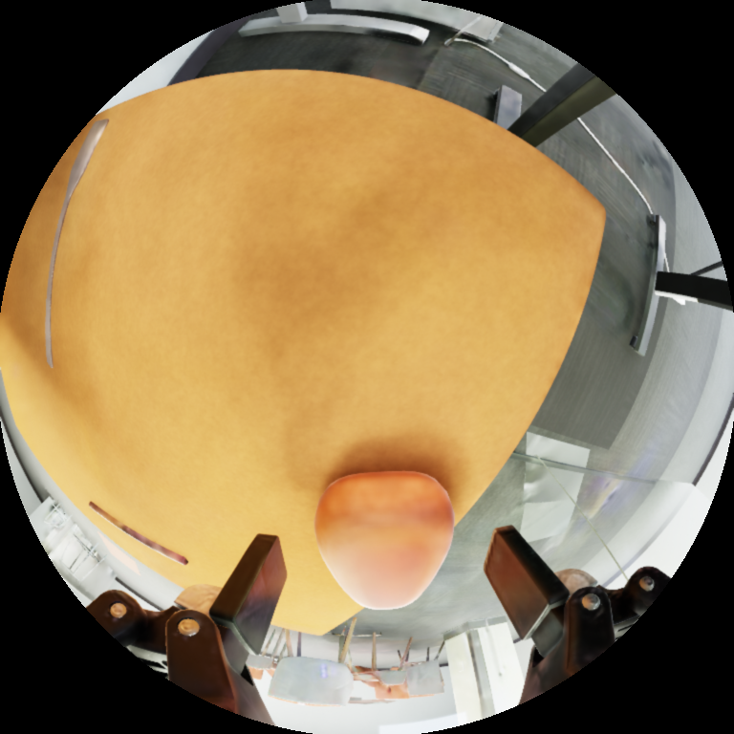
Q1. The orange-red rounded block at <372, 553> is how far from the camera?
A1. Estimated at 2.5 inches.

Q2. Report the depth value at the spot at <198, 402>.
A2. It's roughly 2.8 inches from the lens.

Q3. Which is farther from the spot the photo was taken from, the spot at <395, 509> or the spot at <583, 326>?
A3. I'd go with the spot at <583, 326>.

